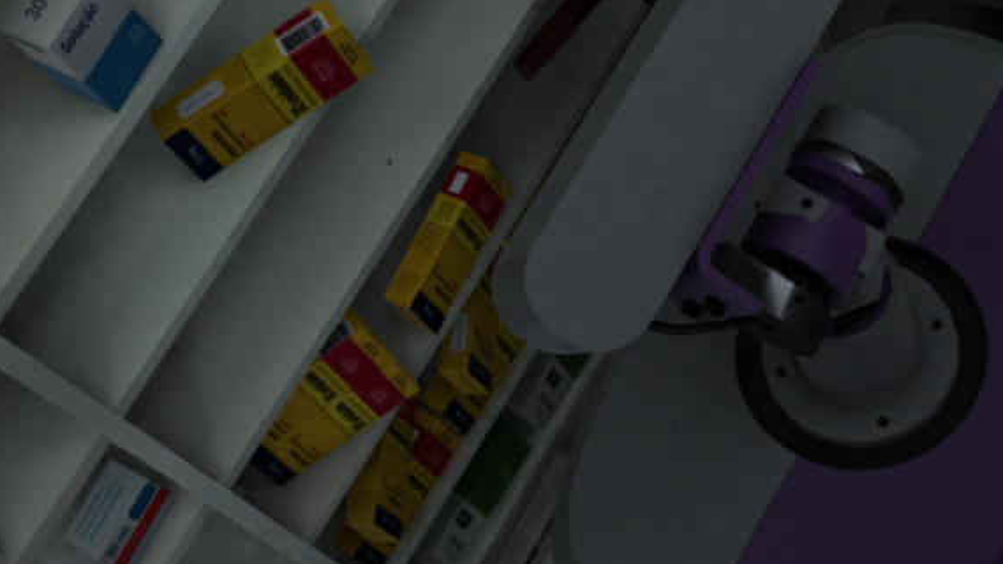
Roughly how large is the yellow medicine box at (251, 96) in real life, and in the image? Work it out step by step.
True size ≈ 12.0 cm
Edge pixels: (173, 149), (350, 32)
Size in pixels = √((350 − 173)² + (149 − 32)²) = 212 px
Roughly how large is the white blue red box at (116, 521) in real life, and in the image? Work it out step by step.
True size ≈ 5.5 cm
Edge pixels: (95, 558), (144, 477)
Size in pixels = √((144 − 95)² + (558 − 477)²) = 95 px
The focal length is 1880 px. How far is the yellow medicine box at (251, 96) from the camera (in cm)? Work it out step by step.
Distance from the camera = focal length × true size / size in pixels = 1880 × 12.0 / 212 = 106.4 cm
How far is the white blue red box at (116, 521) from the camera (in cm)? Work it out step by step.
Distance from the camera = focal length × true size / size in pixels = 1880 × 5.5 / 95 = 108.8 cm
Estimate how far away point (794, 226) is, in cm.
57.7
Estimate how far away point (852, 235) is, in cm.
57.8
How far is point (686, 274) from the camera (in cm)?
57.0
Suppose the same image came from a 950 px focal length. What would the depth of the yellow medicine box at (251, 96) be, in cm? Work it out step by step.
Distance from the camera = focal length × true size / size in pixels = 950 × 12.0 / 212 = 53.8 cm
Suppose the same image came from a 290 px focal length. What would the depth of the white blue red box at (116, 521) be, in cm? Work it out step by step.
Distance from the camera = focal length × true size / size in pixels = 290 × 5.5 / 95 = 16.8 cm
